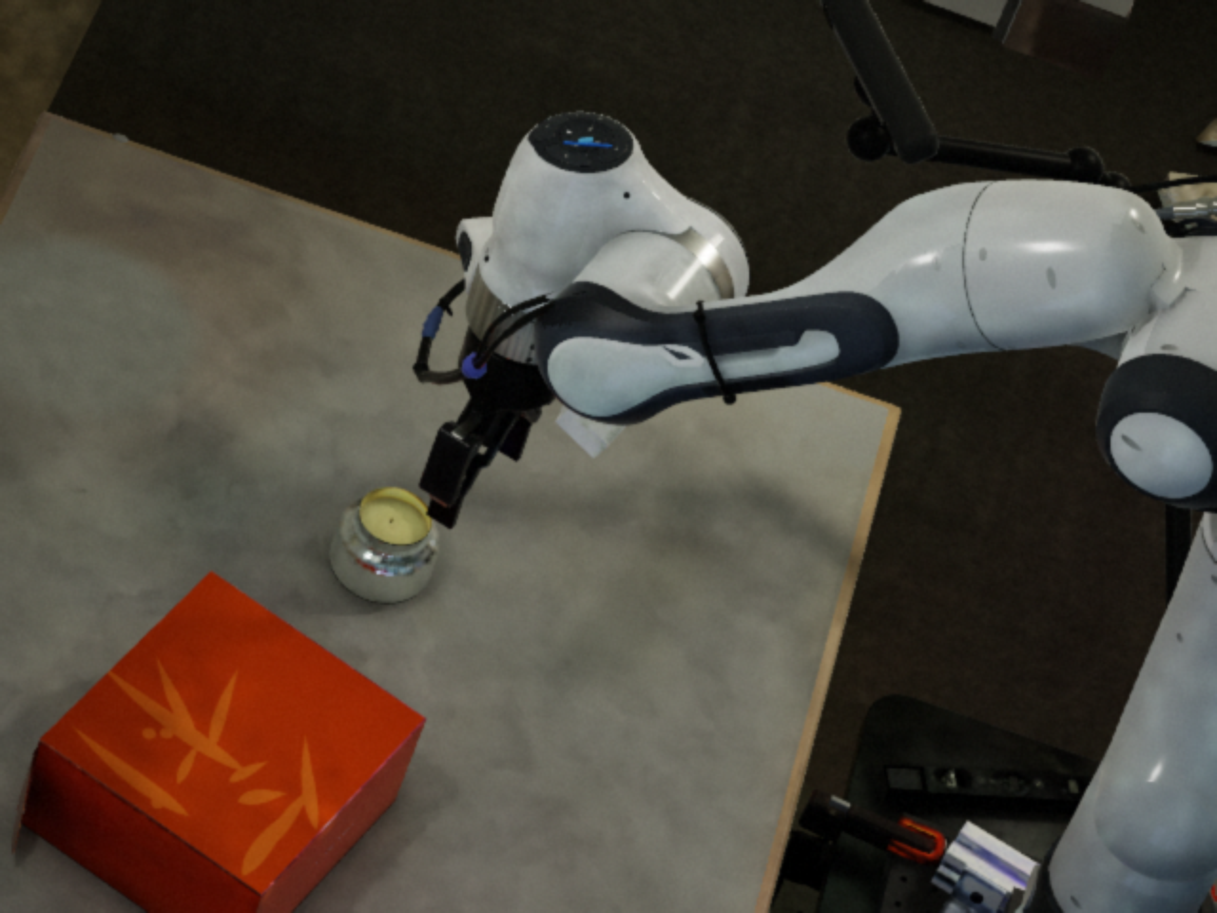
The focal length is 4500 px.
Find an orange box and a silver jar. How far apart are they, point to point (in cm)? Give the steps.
Orange box: at (208, 813), depth ≈ 319.2 cm
Silver jar: at (375, 531), depth ≈ 347.1 cm
Difference across the image ≈ 22.1 cm
Depth difference = 347.1 - 319.2 = 27.9 cm
Straight-line distance = √(difference across the image² + depth difference²) = √(22.1² + 27.9²) = 35.6 cm
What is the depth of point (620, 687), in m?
3.49
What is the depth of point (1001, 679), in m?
4.61
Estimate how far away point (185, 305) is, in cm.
363.8
